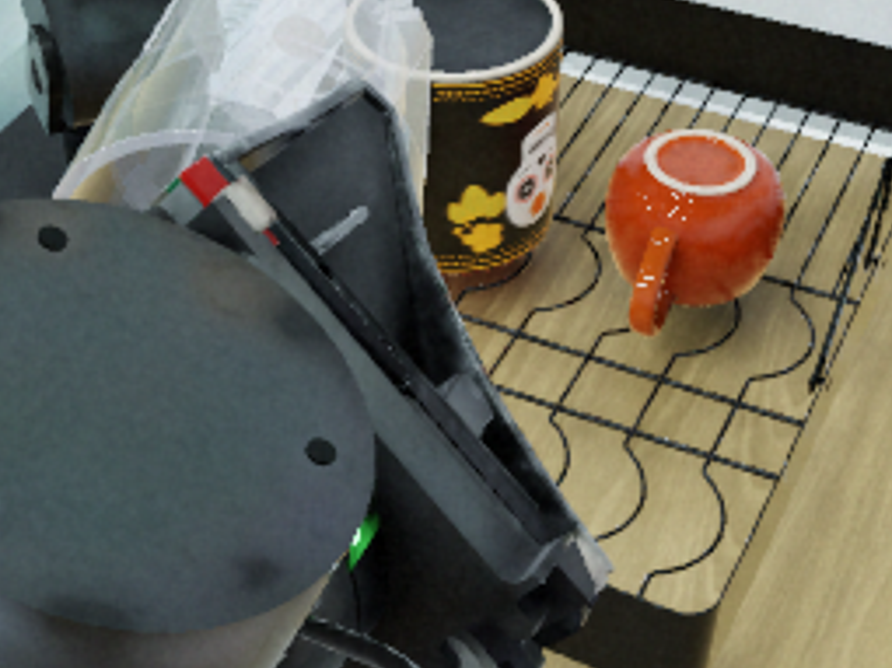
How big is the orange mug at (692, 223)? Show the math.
Physical size: about 8.3 cm
Opposite edges: (608, 247), (783, 199)
Size in pixels = sqrt((783 - 608)^2 + (247 - 199)^2) = 181 px
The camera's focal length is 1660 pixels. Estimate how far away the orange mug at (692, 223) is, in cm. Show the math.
Distance = focal length * physical size / size in pixels = 1660 * 8.3 / 181 = 76.1 cm
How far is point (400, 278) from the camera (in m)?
0.33
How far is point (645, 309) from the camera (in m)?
0.75
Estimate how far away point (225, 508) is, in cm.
15.9
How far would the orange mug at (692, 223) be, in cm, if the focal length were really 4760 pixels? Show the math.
Distance = focal length * physical size / size in pixels = 4760 * 8.3 / 181 = 218.3 cm
